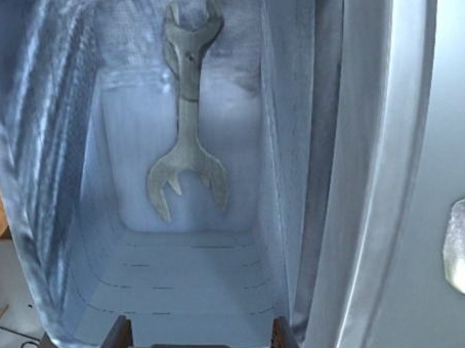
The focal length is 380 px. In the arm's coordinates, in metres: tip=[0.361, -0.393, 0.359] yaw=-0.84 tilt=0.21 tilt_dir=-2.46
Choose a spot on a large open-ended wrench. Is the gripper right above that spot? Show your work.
Large open-ended wrench: pixel (159, 173)
Going straight down, the gripper lands at: (213, 133)
Gap right in the picture ≈ -0.087 m
Gap up in the picture ≈ -0.061 m
Picture right, in the arm's axes = (cos(yaw), sin(yaw)) = (cos(-0.84), sin(-0.84)) = (0.667, -0.745)
Picture up, in the arm's axes = (-sin(yaw), cos(yaw)) = (0.745, 0.667)
Move = gap right × picture right + gap up × picture up = -0.087 × (0.667, -0.745) + (-0.061) × (0.745, 0.667) = (-0.103, 0.024) m
Target = tip + move = (0.361, -0.393) + (-0.103, 0.024) = (0.258, -0.369) m
Distance to move = √((-0.103)² + 0.024²) = 0.106 m
Lined up (within 0.02 m)? 0.106 ≥ 0.02, so no
